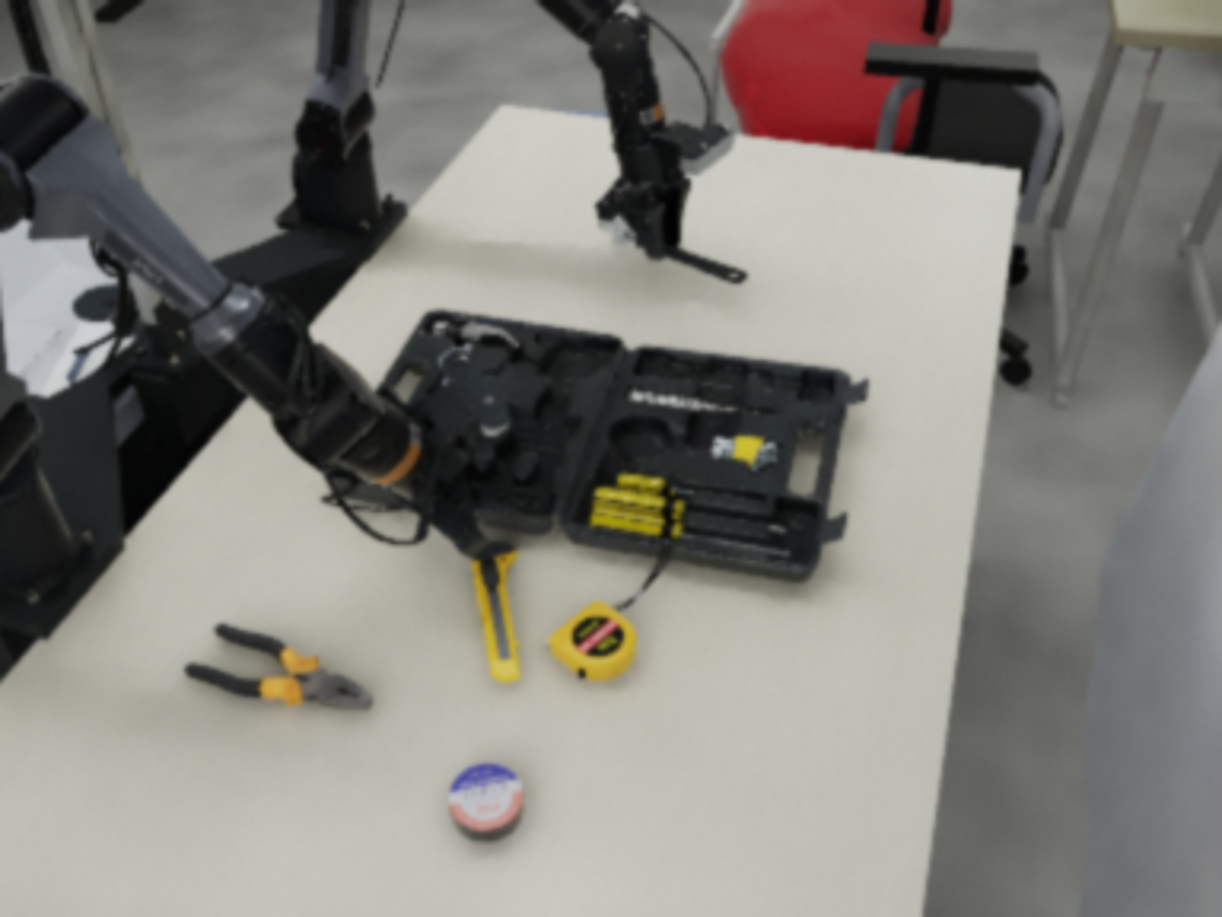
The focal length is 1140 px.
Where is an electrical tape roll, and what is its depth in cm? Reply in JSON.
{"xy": [498, 797], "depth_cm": 78.6}
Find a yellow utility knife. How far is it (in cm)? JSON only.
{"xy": [504, 641], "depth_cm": 90.0}
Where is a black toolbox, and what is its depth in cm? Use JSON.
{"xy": [587, 383], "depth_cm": 110.4}
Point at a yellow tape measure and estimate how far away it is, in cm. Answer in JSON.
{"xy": [606, 647], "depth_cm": 87.2}
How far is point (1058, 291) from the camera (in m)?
2.391
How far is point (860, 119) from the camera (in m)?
2.051
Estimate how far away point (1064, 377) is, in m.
2.181
